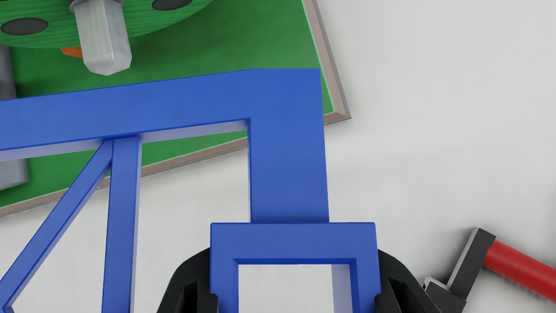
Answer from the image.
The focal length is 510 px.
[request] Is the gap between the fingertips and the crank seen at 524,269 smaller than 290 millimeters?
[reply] Yes
